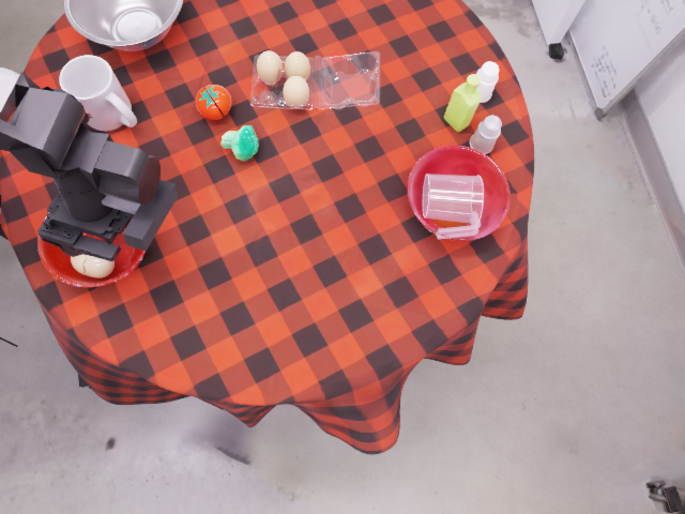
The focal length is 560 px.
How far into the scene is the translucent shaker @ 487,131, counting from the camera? 91.7cm
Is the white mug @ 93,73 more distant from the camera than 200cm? no
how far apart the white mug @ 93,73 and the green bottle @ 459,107 60.7cm
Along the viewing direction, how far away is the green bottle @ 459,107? 93.2cm
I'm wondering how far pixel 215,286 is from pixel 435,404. 89.1cm
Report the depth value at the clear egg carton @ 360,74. 99.3cm
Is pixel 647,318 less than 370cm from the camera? yes
